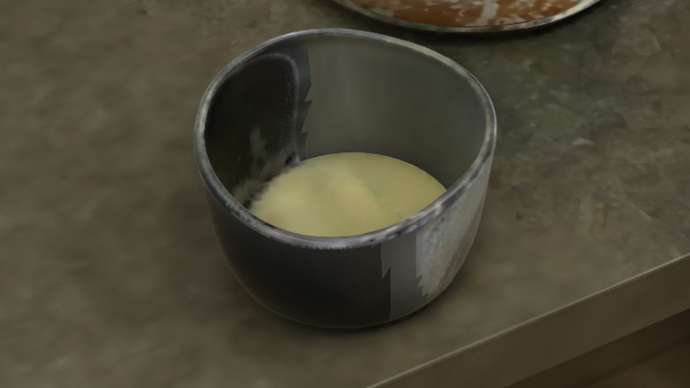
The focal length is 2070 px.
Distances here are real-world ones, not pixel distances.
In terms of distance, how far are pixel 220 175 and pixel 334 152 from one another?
114 millimetres

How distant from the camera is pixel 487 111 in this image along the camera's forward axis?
152.3 centimetres

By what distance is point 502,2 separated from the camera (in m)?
1.79

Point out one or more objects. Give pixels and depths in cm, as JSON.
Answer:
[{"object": "metal pot", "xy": [315, 220], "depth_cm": 161.0}]

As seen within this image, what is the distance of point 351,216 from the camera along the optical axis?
5.283 ft

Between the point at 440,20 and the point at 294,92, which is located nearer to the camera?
the point at 294,92

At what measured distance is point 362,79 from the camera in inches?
63.59

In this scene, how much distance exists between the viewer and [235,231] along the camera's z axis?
4.863 feet

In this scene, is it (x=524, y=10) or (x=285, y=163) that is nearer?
(x=285, y=163)

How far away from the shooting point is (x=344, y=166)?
5.408ft

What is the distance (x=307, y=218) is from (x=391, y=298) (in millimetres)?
138

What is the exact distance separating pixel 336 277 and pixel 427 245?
0.229 ft

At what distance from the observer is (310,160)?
1655mm

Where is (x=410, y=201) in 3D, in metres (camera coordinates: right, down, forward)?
(0.051, 0.006, 1.618)

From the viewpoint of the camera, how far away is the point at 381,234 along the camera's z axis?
1445 millimetres

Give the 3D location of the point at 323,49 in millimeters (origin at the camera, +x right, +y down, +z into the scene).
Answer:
(-17, -112, 1598)

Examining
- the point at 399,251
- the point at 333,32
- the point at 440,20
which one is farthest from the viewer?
the point at 440,20

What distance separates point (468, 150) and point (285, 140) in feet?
0.50
